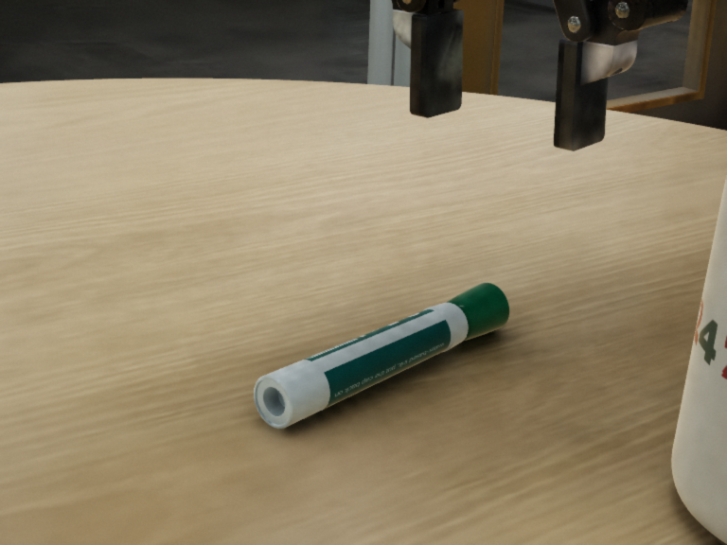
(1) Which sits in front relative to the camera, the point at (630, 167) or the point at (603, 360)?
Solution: The point at (603, 360).
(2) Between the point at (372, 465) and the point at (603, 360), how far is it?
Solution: Approx. 119 mm.
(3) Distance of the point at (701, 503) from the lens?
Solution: Approx. 385 mm.
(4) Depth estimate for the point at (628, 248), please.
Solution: Approx. 614 mm.
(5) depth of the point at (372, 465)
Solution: Approx. 423 mm.
